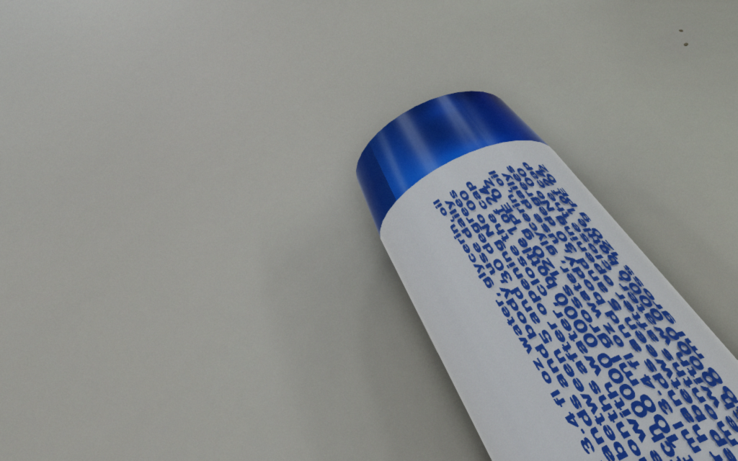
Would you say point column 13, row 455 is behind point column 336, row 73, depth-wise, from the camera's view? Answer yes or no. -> no
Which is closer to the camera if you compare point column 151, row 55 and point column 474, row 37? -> point column 474, row 37
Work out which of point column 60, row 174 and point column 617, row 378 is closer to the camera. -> point column 617, row 378
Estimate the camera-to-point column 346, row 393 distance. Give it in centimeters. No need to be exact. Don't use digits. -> thirteen centimetres
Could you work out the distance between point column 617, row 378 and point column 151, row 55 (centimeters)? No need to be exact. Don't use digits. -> twenty-one centimetres
